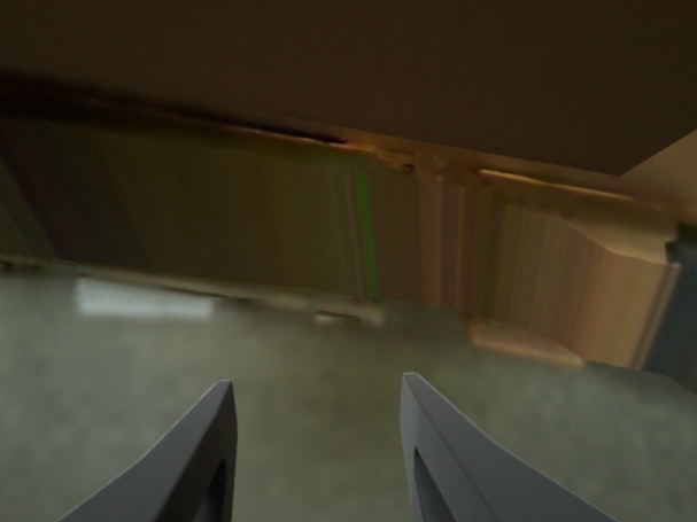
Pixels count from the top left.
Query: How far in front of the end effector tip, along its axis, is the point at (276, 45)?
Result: approx. 16.8 inches
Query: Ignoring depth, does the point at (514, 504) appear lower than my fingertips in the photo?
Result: yes
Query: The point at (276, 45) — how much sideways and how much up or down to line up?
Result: left by 1.1 inches / up by 1.0 inches
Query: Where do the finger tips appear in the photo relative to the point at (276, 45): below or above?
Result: below
